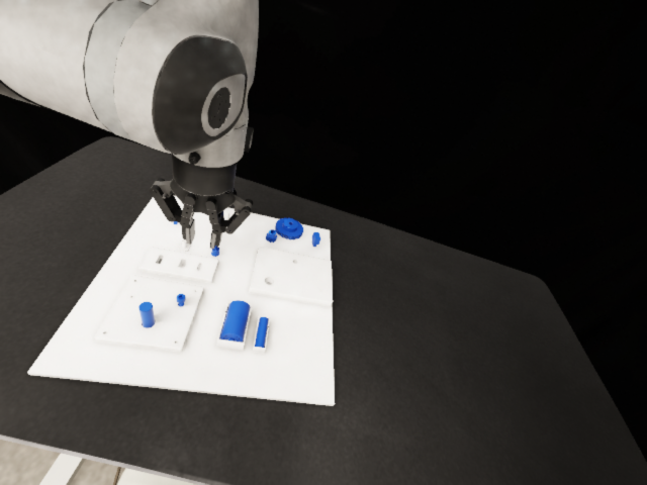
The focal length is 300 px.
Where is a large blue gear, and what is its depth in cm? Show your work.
Pixel: (295, 230)
Edge pixels: (275, 225), (303, 232)
Size in the image = √((303 - 275)² + (232 - 225)²) = 29 px
Physical size ≈ 6.3 cm
Depth = focal length · physical size / size in the image = 300 · 6.3 / 29 = 65.2 cm
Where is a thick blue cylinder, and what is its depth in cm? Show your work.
Pixel: (243, 309)
Edge pixels: (231, 340), (240, 300)
Size in the image = √((240 - 231)² + (340 - 300)²) = 41 px
Physical size ≈ 6.1 cm
Depth = focal length · physical size / size in the image = 300 · 6.1 / 41 = 44.6 cm
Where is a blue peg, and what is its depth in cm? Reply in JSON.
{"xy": [147, 321], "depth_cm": 41.5}
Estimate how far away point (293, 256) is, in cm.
59.9
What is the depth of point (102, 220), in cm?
55.1
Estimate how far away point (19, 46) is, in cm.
18.6
